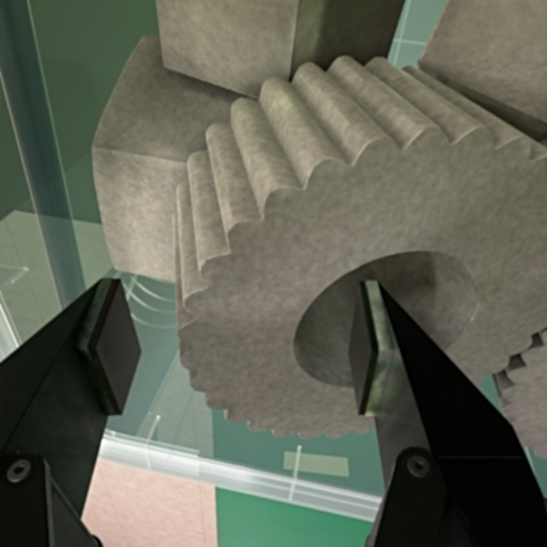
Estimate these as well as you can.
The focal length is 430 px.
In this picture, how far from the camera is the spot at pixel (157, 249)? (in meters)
0.156

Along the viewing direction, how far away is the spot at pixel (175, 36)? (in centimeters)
12.5

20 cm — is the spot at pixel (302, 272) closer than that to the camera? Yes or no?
Yes

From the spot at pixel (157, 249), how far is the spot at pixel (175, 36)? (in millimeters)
69

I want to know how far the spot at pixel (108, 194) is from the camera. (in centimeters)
14.6

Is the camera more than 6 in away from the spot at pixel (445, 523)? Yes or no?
No

